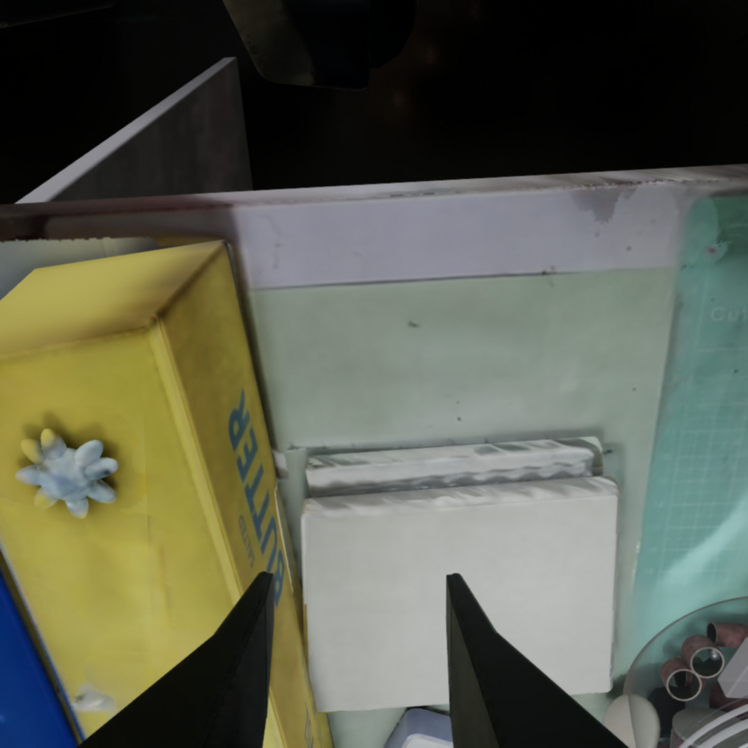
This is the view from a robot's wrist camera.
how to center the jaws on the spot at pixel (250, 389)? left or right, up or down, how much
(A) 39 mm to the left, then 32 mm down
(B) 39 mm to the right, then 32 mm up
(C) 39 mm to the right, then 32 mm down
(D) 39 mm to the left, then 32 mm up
D
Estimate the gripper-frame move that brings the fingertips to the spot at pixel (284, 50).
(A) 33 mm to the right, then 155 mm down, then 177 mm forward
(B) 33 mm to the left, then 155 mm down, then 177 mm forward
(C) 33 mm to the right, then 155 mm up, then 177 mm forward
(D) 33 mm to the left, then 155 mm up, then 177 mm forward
D
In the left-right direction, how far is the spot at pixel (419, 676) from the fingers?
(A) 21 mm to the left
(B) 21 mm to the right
B
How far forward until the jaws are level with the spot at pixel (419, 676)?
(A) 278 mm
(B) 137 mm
B
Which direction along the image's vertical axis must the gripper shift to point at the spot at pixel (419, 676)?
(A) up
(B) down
B
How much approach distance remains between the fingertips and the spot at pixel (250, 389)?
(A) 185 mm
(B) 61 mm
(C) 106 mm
C
